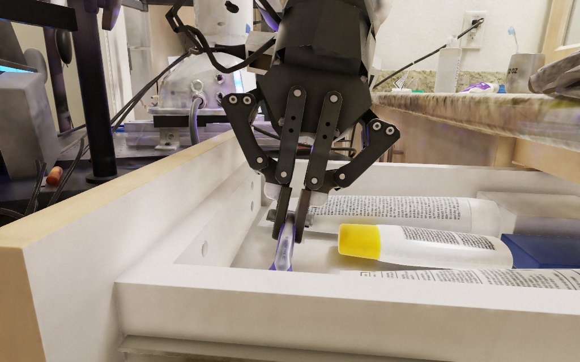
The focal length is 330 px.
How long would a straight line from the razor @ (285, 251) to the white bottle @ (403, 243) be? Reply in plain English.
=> The actual distance between the razor @ (285, 251) and the white bottle @ (403, 243) is close to 8.8 centimeters.
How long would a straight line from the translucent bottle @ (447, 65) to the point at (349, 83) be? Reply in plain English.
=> The actual distance between the translucent bottle @ (447, 65) and the point at (349, 83) is close to 85.9 centimeters.
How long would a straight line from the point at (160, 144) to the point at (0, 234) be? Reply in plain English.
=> The actual distance between the point at (160, 144) and the point at (0, 234) is close to 51.6 centimeters.
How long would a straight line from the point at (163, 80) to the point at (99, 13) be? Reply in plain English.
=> The actual distance between the point at (163, 80) and the point at (99, 13) is close to 84.5 centimeters.
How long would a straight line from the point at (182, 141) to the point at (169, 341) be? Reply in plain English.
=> The actual distance between the point at (182, 141) and the point at (169, 341) is close to 50.6 centimeters.
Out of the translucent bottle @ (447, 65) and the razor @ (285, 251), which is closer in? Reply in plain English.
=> Out of the translucent bottle @ (447, 65) and the razor @ (285, 251), closest to the camera is the razor.
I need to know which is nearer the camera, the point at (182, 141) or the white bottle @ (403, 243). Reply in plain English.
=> Between the point at (182, 141) and the white bottle @ (403, 243), the lens is nearest to the white bottle @ (403, 243).
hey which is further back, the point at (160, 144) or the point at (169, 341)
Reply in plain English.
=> Between the point at (160, 144) and the point at (169, 341), the more distant from the lens is the point at (160, 144).
